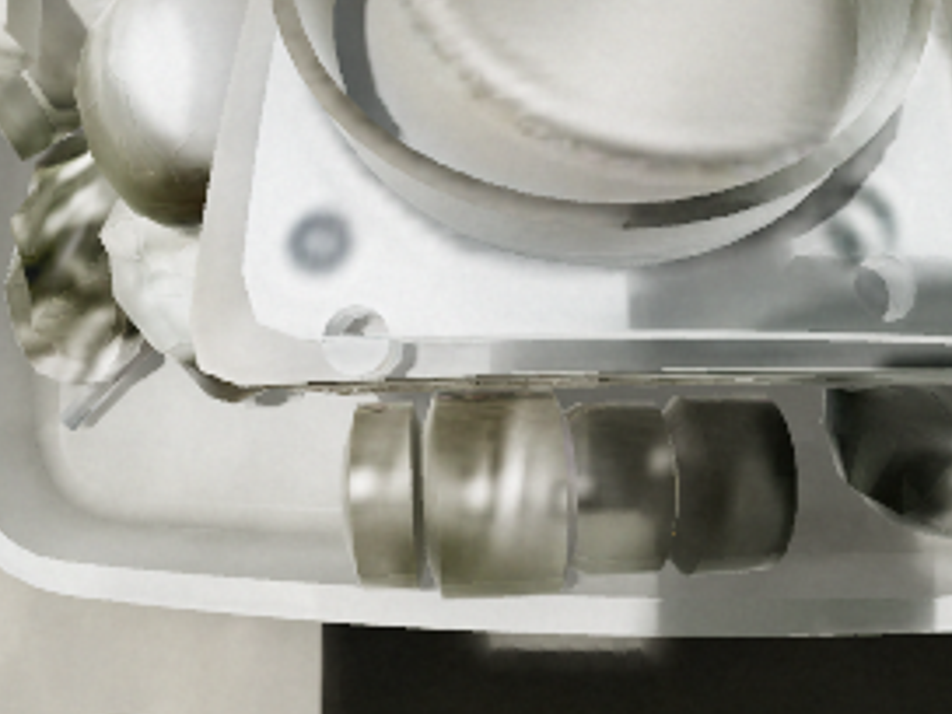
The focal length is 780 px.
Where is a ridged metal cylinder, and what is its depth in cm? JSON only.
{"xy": [642, 498], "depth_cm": 12.7}
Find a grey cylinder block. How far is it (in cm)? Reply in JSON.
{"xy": [586, 82], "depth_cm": 8.5}
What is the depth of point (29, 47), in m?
0.100
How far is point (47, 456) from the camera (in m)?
0.163
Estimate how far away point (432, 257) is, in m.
0.087
